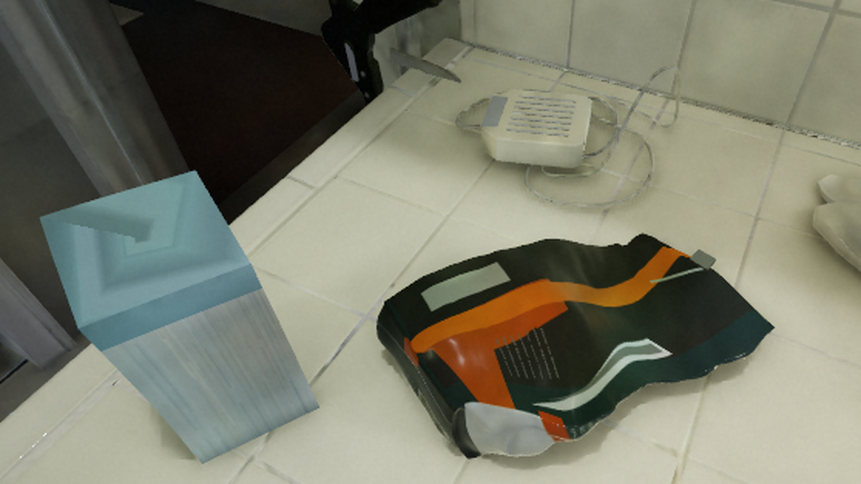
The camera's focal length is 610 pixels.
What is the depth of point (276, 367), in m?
0.321
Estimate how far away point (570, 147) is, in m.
0.494
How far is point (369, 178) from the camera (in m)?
0.512
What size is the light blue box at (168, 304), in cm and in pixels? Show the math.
True size ~ 15.2 cm
Endpoints: (115, 194), (237, 446)
Size in the image = sqrt((237 - 115)**2 + (446 - 194)**2) = 280 px
